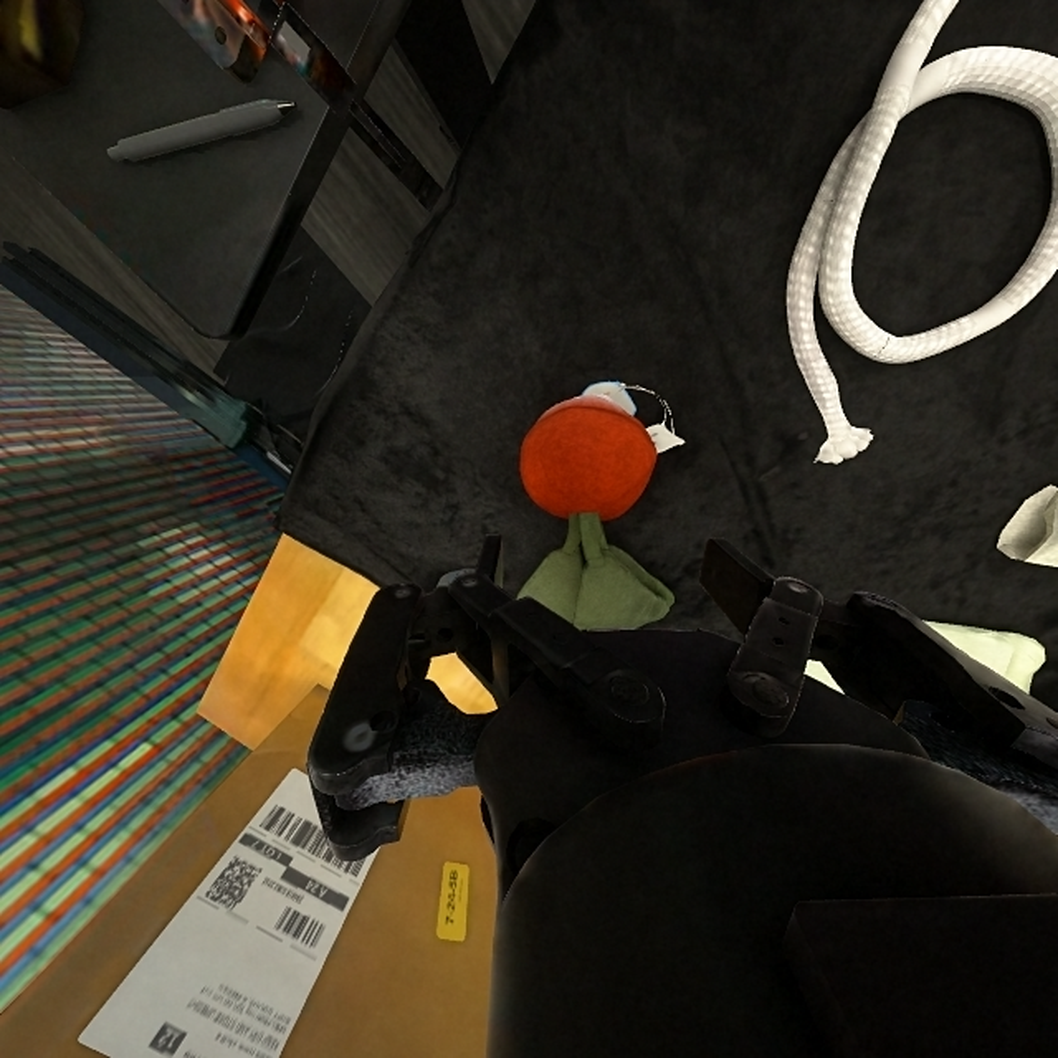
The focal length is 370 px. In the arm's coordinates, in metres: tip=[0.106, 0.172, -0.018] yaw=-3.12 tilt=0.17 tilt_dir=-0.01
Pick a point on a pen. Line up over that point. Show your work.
Pen: at (247, 121)
Where the gripper would land: (598, 505)
Gap right in the image ≈ -0.224 m
Gap up in the image ≈ 0.220 m
Image right, in the arm's axes = (cos(yaw), sin(yaw)) = (cos(-3.12), sin(-3.12)) = (-1.000, -0.022)
Image up, in the arm's axes = (-sin(yaw), cos(yaw)) = (0.022, -1.000)
Move = gap right × image right + gap up × image up = -0.224 × (-1.000, -0.022) + 0.220 × (0.022, -1.000) = (0.229, -0.215) m
New position = tip + move = (0.106, 0.172) + (0.229, -0.215) = (0.335, -0.043) m
Distance to move = √(0.229² + (-0.215)²) = 0.314 m
Already lined up (within 0.02 m)? 0.314 ≥ 0.02, so no
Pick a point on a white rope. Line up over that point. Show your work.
White rope: at (1034, 71)
Where the gripper would land: (598, 505)
Gap right in the image ≈ 0.181 m
Gap up in the image ≈ 0.200 m
Image right, in the arm's axes = (cos(yaw), sin(yaw)) = (cos(-3.12), sin(-3.12)) = (-1.000, -0.022)
Image up, in the arm's axes = (-sin(yaw), cos(yaw)) = (0.022, -1.000)
Move = gap right × image right + gap up × image up = 0.181 × (-1.000, -0.022) + 0.200 × (0.022, -1.000) = (-0.177, -0.204) m
New position = tip + move = (0.106, 0.172) + (-0.177, -0.204) = (-0.071, -0.032) m
Distance to move = √((-0.177)² + (-0.204)²) = 0.270 m
Already lined up (within 0.02 m)? 0.270 ≥ 0.02, so no
